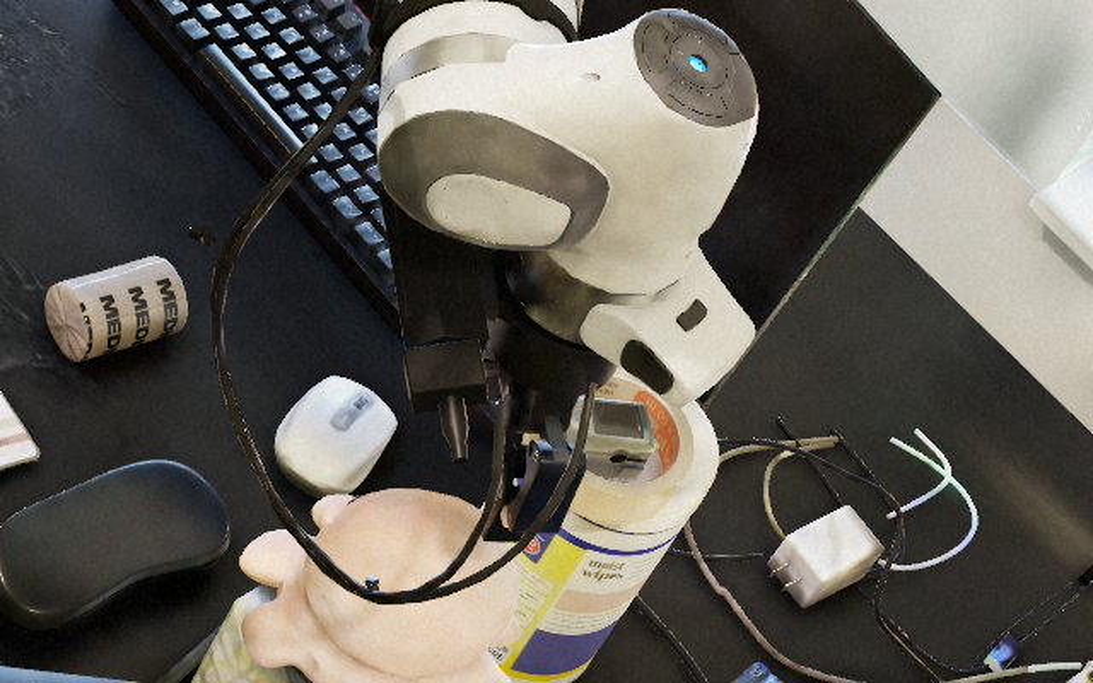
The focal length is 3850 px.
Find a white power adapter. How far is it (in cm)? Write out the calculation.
Position in the image: (827, 543)
Opposite edges: (780, 580), (870, 532)
Apparent size = sqrt((870 - 780)**2 + (580 - 532)**2) = 102 px
Real size ~ 6.8 cm
Depth = focal length * real size / apparent size = 3850 * 6.8 / 102 = 256.7 cm
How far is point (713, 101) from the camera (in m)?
1.84
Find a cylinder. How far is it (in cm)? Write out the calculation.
Position in the image: (128, 303)
Opposite edges: (49, 327), (184, 288)
Apparent size = sqrt((184 - 49)**2 + (327 - 288)**2) = 141 px
Real size ~ 8.7 cm
Depth = focal length * real size / apparent size = 3850 * 8.7 / 141 = 237.6 cm
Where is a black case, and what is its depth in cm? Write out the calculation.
Position in the image: (149, 526)
Opposite edges: (79, 485), (128, 602)
Apparent size = sqrt((128 - 79)**2 + (602 - 485)**2) = 127 px
Real size ~ 7.7 cm
Depth = focal length * real size / apparent size = 3850 * 7.7 / 127 = 233.4 cm
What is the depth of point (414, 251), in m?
1.96
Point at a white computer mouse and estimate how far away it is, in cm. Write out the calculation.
Position in the image: (345, 427)
Opposite edges: (293, 408), (372, 467)
Apparent size = sqrt((372 - 293)**2 + (467 - 408)**2) = 99 px
Real size ~ 6.2 cm
Depth = focal length * real size / apparent size = 3850 * 6.2 / 99 = 241.1 cm
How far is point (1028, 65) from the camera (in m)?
2.76
